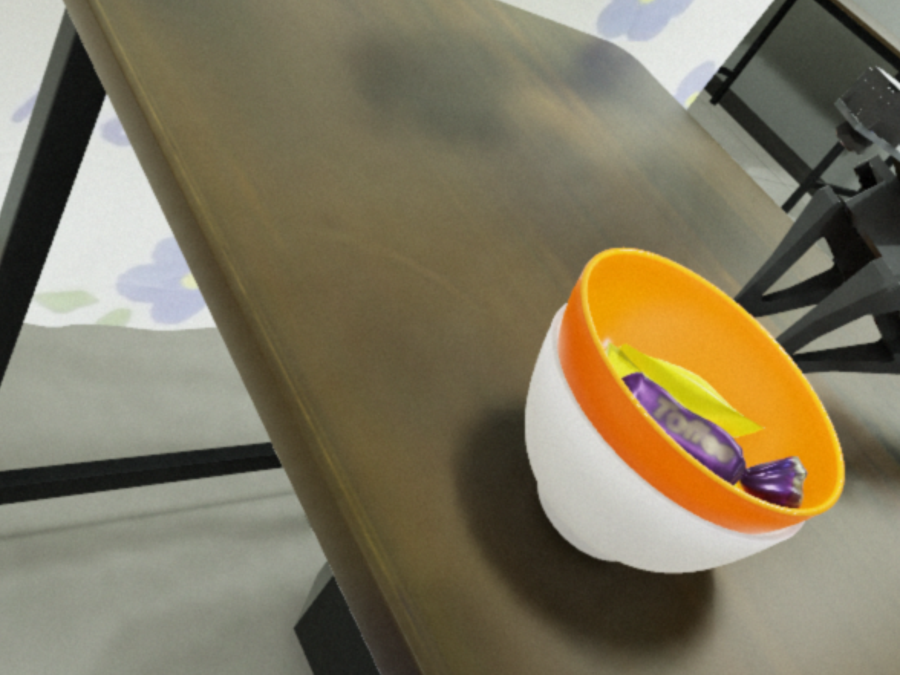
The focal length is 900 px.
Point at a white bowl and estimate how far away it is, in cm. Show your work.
Location: (577, 490)
Edge pixels: (529, 387), (723, 564)
Apparent size = sqrt((723 - 529)^2 + (564 - 387)^2) = 263 px
Physical size ≈ 8.7 cm
Depth = focal length * physical size / apparent size = 900 * 8.7 / 263 = 29.8 cm
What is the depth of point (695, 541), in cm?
28.6
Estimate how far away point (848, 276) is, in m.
0.489
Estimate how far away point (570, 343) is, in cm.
29.5
